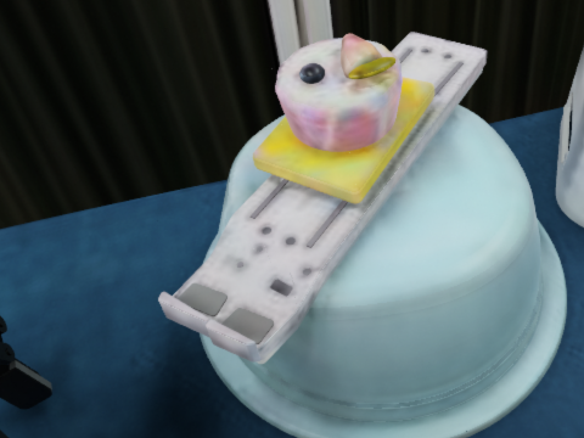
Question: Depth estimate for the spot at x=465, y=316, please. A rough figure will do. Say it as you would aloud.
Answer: Thirty-three centimetres.

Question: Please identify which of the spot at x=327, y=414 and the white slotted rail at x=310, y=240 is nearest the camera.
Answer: The white slotted rail at x=310, y=240.

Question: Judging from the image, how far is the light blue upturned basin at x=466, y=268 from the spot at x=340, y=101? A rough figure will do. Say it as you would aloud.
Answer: Eleven centimetres.

